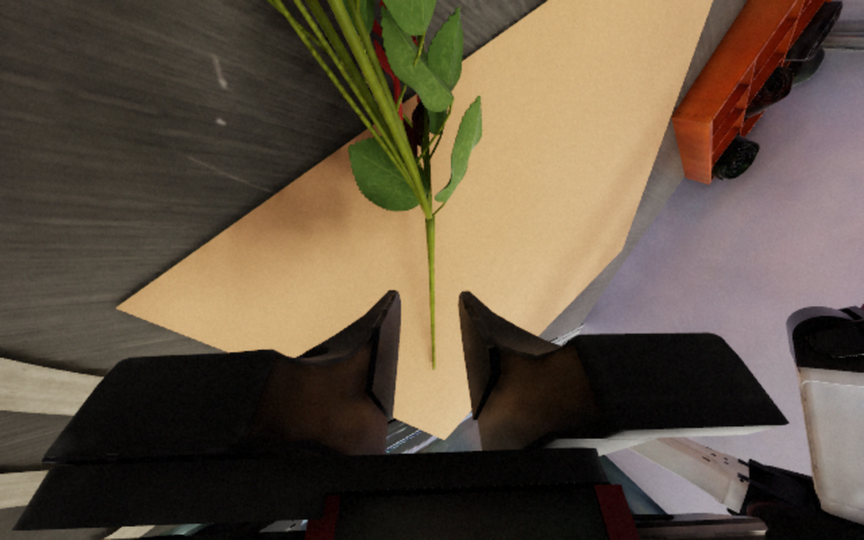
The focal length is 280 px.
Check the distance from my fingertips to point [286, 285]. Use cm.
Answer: 9.0 cm
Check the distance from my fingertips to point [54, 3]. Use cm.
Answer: 15.2 cm
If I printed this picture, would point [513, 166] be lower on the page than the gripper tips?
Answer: no
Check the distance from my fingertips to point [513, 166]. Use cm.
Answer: 15.8 cm
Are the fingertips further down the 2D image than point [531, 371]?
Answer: no
